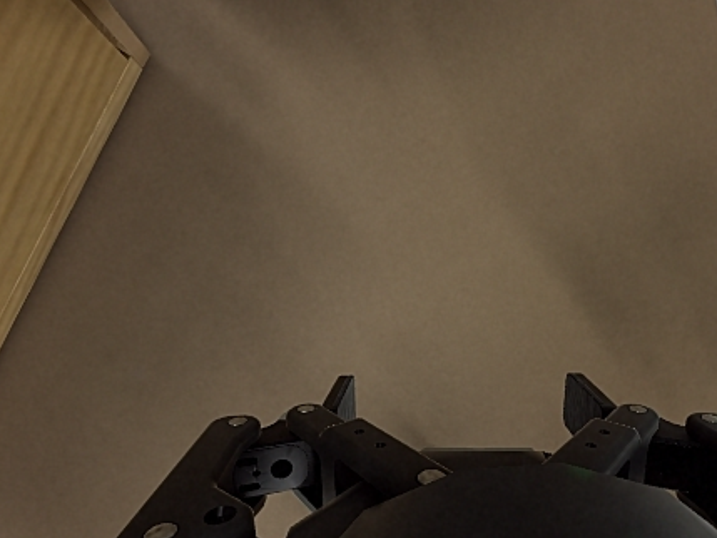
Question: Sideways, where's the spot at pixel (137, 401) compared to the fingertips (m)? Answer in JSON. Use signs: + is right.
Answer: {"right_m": -0.242}

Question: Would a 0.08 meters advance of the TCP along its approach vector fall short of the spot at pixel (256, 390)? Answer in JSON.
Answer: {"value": true}

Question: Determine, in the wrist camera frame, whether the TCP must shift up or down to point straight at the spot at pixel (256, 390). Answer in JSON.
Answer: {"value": "down"}

